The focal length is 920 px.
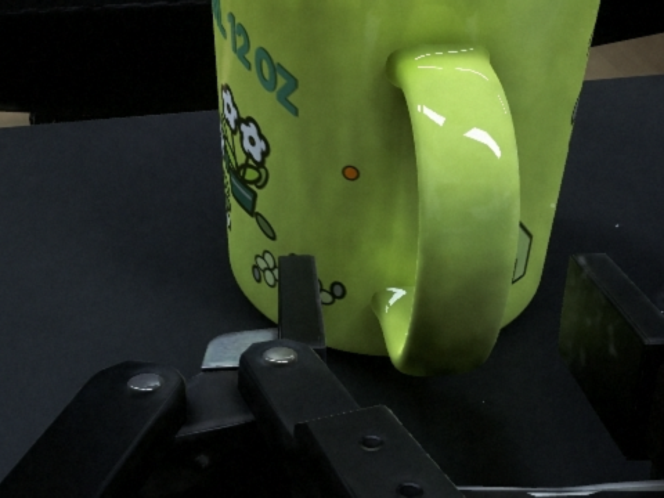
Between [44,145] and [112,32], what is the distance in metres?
0.07

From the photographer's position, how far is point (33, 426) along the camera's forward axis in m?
0.20

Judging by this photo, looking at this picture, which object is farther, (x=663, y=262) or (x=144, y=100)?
(x=144, y=100)

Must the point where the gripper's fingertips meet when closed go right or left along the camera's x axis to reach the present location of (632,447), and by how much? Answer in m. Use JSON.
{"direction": "right", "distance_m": 0.028}

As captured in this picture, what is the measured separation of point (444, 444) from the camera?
0.20m

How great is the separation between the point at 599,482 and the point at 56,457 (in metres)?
0.12

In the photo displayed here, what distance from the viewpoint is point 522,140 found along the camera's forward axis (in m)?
0.19

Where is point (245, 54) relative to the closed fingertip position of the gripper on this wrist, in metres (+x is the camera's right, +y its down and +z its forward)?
(-0.038, -0.049, 0.007)

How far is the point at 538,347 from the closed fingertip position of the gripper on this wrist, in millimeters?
55

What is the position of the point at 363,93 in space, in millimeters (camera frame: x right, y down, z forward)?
(6, -30, 176)

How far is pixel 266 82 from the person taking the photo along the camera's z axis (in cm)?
18.6

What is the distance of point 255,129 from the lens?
19.6 centimetres

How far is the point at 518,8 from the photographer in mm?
169

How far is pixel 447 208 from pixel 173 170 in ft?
0.49

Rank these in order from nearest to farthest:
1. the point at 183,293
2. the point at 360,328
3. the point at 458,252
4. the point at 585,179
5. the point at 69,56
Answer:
the point at 458,252
the point at 360,328
the point at 183,293
the point at 585,179
the point at 69,56

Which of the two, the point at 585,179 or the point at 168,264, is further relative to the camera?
the point at 585,179

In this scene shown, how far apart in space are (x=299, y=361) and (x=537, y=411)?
96 mm

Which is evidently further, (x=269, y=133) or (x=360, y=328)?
(x=360, y=328)

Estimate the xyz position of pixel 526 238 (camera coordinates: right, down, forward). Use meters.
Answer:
(0.044, -0.002, 0.212)

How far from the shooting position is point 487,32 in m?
0.17

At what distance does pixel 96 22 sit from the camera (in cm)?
34.2

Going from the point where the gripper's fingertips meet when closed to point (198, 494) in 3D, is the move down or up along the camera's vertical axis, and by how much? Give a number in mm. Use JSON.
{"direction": "down", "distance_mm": 24}

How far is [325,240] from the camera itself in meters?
0.20

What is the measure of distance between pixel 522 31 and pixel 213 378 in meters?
0.09

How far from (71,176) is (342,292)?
0.373 feet

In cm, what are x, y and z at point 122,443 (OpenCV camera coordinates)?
(-2.5, 2.3, 11.0)

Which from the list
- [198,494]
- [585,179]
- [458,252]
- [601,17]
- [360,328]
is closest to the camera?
[198,494]
